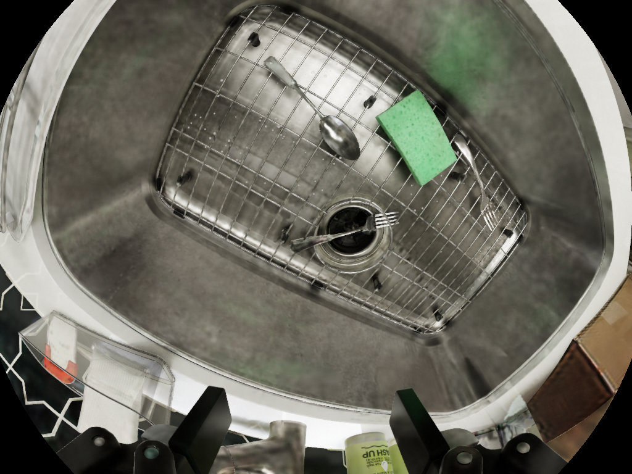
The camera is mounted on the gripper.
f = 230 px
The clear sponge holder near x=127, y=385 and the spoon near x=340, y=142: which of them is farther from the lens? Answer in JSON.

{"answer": "spoon"}

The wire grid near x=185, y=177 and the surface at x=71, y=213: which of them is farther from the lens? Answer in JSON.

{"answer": "wire grid near x=185, y=177"}

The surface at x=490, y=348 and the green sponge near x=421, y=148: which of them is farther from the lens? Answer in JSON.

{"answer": "surface at x=490, y=348"}

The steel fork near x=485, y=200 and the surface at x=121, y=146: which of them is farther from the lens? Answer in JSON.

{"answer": "steel fork near x=485, y=200"}

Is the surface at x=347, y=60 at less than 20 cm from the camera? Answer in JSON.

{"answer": false}

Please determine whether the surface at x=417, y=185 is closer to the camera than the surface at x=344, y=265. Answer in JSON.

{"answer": true}

